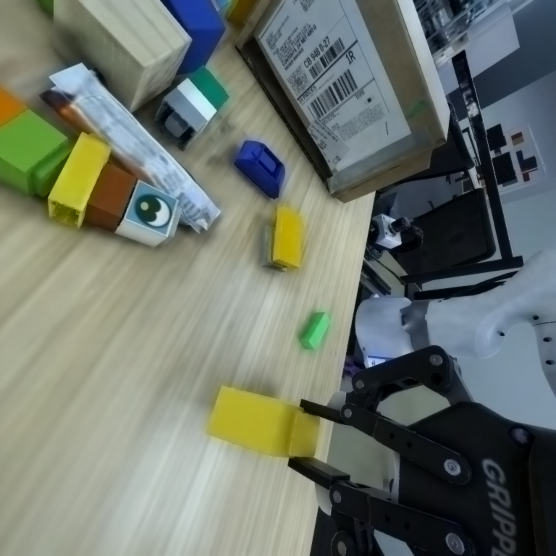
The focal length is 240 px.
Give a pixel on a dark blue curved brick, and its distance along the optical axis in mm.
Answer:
(267, 166), 264 mm

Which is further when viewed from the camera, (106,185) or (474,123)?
(474,123)

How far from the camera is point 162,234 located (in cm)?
17.0

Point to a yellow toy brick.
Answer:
[284, 237]

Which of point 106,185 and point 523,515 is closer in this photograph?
point 523,515

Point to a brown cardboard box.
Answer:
(365, 128)

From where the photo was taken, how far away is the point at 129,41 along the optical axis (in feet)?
0.514

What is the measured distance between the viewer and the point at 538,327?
0.367m

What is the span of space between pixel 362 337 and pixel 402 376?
1.381 feet

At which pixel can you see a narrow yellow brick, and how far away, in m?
(64, 209), 0.160 m

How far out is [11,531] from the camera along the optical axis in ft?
0.410

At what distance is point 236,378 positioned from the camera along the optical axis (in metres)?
0.225

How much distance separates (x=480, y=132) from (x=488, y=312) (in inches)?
24.08

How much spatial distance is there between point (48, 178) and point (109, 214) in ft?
0.114

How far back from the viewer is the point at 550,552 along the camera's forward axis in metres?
0.070

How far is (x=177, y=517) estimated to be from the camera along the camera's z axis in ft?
0.575

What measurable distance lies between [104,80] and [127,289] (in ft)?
0.494

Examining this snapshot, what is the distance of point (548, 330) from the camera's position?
1.149ft

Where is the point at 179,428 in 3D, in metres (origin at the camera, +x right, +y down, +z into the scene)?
(-0.076, 0.115, 0.186)

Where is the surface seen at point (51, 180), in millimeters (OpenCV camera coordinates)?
(-136, -59, 145)

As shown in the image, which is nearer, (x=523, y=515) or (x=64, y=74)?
(x=523, y=515)
